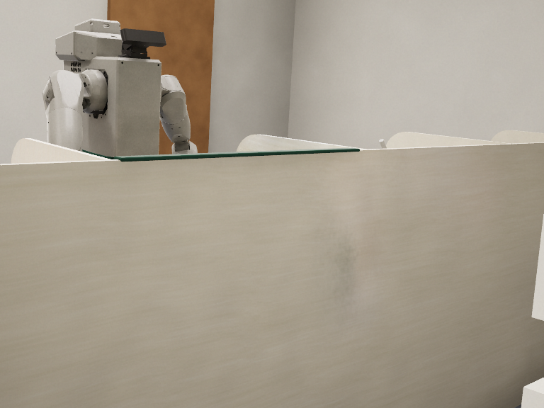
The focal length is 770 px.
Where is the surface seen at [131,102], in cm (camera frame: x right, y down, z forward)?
(-49.1, -35.5, 267.6)

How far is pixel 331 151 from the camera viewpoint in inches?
90.91

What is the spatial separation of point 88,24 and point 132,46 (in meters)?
0.254

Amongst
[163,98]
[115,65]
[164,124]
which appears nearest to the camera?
[115,65]

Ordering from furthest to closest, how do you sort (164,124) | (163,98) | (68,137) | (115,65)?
1. (164,124)
2. (163,98)
3. (115,65)
4. (68,137)

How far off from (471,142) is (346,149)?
3.365 feet

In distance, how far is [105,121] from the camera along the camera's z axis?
2.697 metres

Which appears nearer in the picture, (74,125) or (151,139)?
(74,125)

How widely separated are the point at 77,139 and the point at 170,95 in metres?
0.517

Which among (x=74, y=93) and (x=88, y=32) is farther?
(x=88, y=32)

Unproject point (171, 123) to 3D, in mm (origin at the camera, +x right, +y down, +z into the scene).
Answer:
(-398, -319, 3039)

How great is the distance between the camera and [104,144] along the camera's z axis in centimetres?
271.5

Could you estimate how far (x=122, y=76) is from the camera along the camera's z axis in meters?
2.636

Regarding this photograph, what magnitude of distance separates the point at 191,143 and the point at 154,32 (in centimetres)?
70.7

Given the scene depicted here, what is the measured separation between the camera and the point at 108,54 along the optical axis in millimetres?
2759

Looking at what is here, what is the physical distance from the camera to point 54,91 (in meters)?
2.556

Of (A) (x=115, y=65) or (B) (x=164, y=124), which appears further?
(B) (x=164, y=124)

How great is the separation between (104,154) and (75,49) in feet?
1.275

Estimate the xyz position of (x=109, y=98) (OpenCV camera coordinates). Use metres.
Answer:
(-0.566, -0.367, 2.669)

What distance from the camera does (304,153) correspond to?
2229 millimetres

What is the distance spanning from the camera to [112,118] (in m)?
2.666

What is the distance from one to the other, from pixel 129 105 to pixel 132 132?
0.095 metres

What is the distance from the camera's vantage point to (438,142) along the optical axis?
130.14 inches
